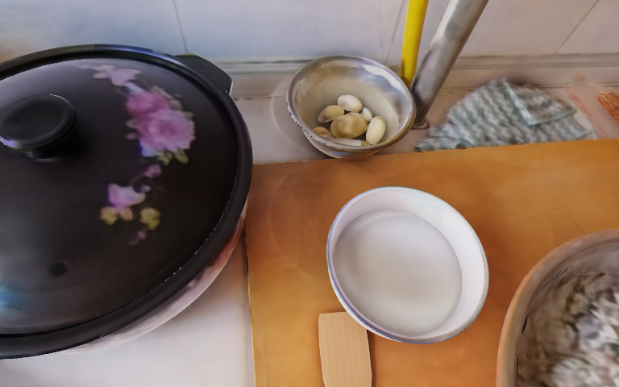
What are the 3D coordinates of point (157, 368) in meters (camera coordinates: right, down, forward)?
(-0.134, 0.154, 0.312)

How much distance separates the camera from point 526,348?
299 millimetres

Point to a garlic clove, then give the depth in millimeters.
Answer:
(334, 114), 456 millimeters

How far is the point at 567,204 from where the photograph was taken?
0.408 metres

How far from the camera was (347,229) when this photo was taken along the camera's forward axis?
322 millimetres

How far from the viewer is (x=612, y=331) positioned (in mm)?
287

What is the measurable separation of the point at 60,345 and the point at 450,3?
0.424 meters

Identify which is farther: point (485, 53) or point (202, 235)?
point (485, 53)

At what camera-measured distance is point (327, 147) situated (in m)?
0.400

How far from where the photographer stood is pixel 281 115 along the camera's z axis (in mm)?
471

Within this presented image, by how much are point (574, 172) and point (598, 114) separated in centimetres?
16.8

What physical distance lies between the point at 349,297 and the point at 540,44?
45.0 cm

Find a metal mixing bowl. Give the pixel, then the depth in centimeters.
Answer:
(600, 257), 30.5 centimeters

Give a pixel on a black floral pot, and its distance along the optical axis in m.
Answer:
(179,288), 0.237 m

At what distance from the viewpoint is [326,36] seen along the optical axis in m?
0.430

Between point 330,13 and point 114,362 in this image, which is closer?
point 114,362

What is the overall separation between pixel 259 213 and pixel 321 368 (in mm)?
158

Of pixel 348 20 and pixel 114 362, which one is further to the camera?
pixel 348 20

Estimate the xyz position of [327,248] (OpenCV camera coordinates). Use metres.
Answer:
(0.014, 0.044, 0.281)

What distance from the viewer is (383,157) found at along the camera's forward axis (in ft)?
1.375
